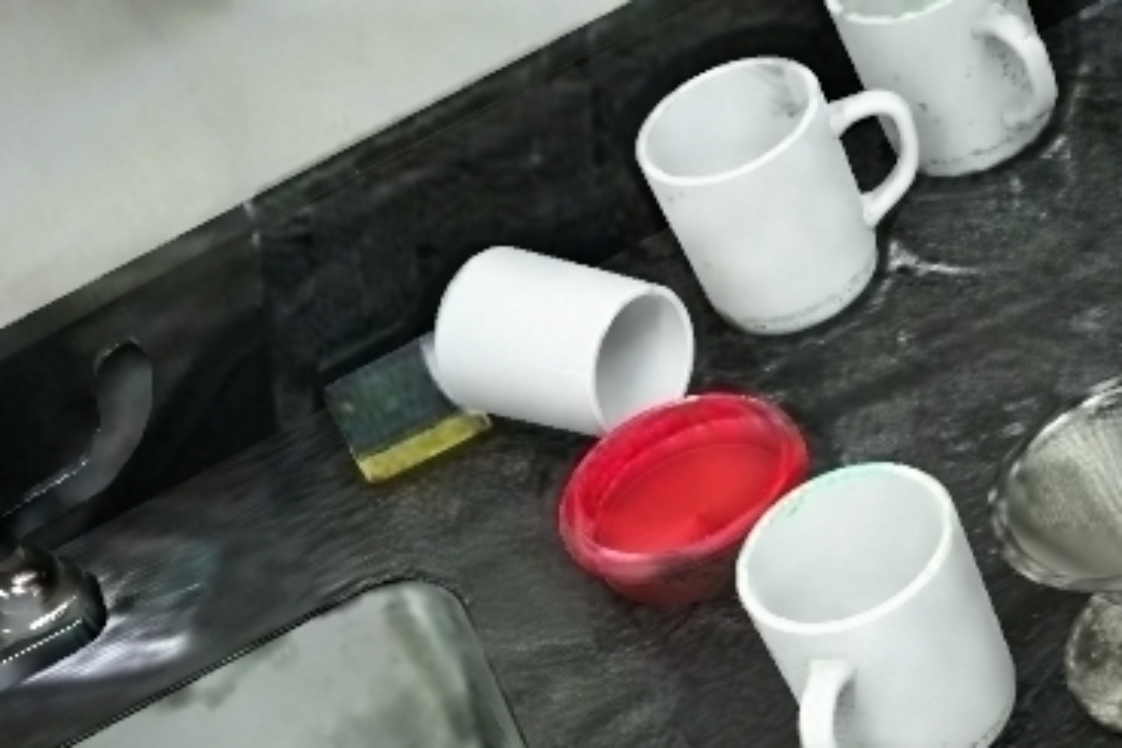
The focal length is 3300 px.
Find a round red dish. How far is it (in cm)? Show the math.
Position in the image: (633, 527)
Edges: (614, 588), (743, 395)
Size in pixels = √((743 - 614)² + (588 - 395)²) = 232 px
Actual size ≈ 9.6 cm
Depth = focal length · actual size / size in pixels = 3300 · 9.6 / 232 = 136.6 cm
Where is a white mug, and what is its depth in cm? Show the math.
Position in the image: (849, 579)
Edges: (778, 668), (984, 585)
Size in pixels = √((984 - 778)² + (668 - 585)²) = 222 px
Actual size ≈ 7.7 cm
Depth = focal length · actual size / size in pixels = 3300 · 7.7 / 222 = 114.5 cm
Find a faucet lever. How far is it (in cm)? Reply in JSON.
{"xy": [110, 448], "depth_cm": 139.1}
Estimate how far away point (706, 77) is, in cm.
137.8
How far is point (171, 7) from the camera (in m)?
1.35
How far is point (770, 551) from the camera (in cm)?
116.9
